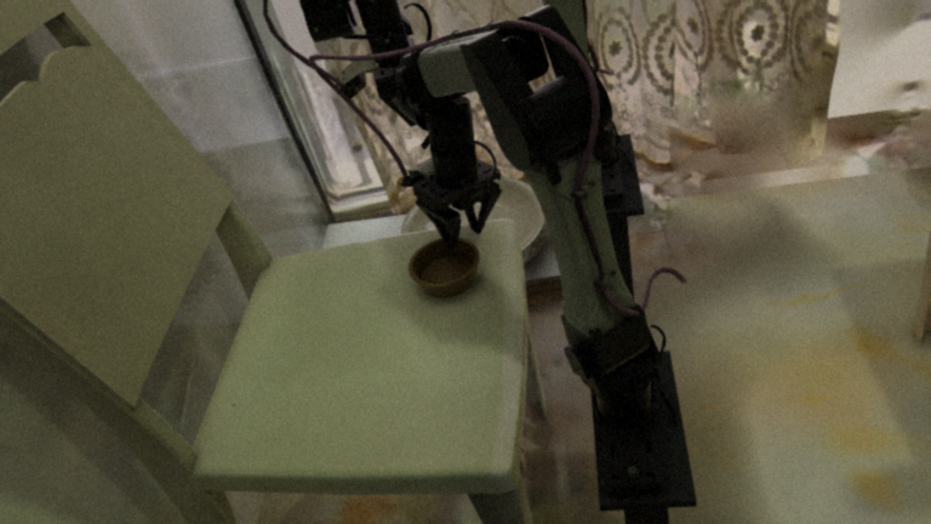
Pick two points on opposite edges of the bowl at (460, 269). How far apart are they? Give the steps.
Real span ~ 9.9 cm
Edges: (408, 268), (478, 268)
Apparent span = 478 - 408 = 70 px
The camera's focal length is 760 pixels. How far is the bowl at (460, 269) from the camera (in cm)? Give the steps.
Depth = focal length * real span / apparent span = 760 * 9.9 / 70 = 107.5 cm
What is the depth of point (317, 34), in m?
1.042
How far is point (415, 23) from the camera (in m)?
1.521
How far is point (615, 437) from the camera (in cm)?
85.5
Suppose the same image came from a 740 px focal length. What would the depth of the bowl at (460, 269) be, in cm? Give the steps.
Depth = focal length * real span / apparent span = 740 * 9.9 / 70 = 104.7 cm
